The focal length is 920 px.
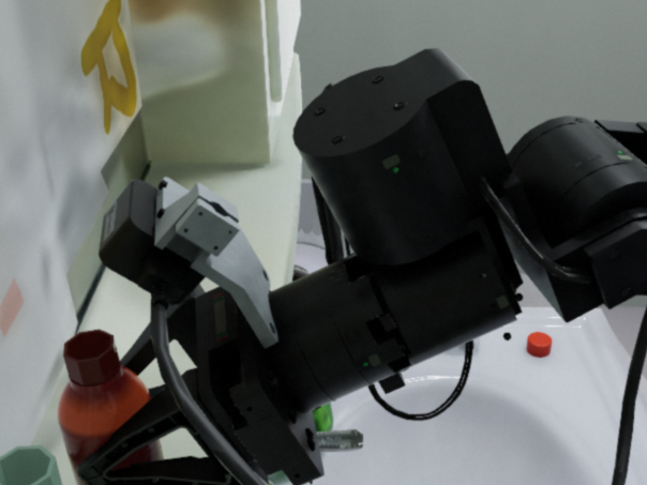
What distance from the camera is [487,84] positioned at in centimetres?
210.4

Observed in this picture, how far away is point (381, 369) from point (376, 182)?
0.10 meters

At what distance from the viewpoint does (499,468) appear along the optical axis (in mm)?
1013

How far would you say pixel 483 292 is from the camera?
38.2 centimetres

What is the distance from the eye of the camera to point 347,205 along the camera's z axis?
0.35 m

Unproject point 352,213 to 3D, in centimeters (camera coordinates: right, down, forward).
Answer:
(1.1, -1.1, 35.6)

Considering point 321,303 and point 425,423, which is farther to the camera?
point 425,423

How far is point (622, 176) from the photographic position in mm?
371

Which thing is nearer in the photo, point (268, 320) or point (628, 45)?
point (268, 320)

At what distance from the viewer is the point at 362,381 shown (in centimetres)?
40.0

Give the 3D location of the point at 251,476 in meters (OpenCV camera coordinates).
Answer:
(-0.023, 0.074, 0.289)

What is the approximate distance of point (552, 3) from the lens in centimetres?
199.5

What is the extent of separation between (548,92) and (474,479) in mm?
1295

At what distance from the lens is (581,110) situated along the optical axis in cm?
212.8

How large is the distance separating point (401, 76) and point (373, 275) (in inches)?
3.63

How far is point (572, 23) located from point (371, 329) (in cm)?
178.3

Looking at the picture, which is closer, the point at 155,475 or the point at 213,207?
the point at 213,207
